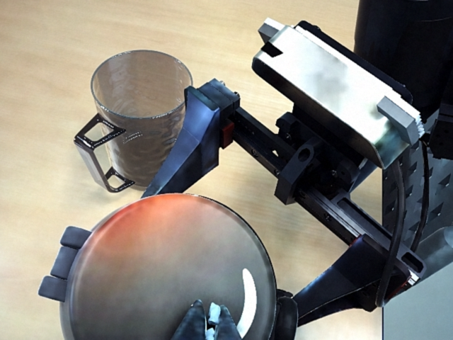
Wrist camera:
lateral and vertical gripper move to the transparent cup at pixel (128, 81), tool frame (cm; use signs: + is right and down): -8.2, 2.2
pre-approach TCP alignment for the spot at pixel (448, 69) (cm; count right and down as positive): 13.6, -1.7
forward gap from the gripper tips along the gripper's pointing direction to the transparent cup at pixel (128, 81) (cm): 28.4
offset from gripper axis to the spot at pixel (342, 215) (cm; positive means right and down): 6.9, 5.3
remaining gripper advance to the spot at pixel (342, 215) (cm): 12.7
